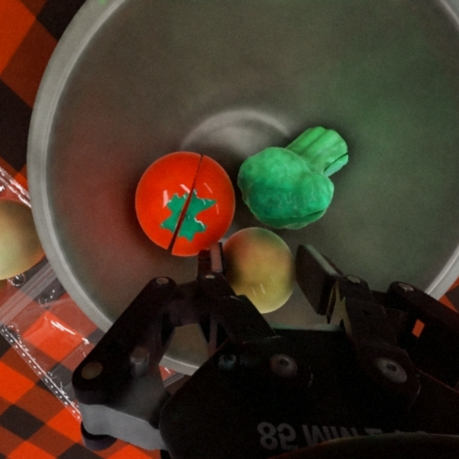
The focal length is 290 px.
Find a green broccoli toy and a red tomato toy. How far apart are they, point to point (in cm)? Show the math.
Green broccoli toy: at (294, 183), depth ≈ 14.4 cm
Red tomato toy: at (210, 223), depth ≈ 15.9 cm
Difference across the image ≈ 4.5 cm
Depth difference = 15.9 - 14.4 = 1.5 cm
Distance = √(difference across the image² + depth difference²) = √(4.5² + 1.5²) = 4.7 cm
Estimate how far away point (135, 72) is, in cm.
13.2
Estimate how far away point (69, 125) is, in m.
0.119
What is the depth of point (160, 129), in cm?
17.2
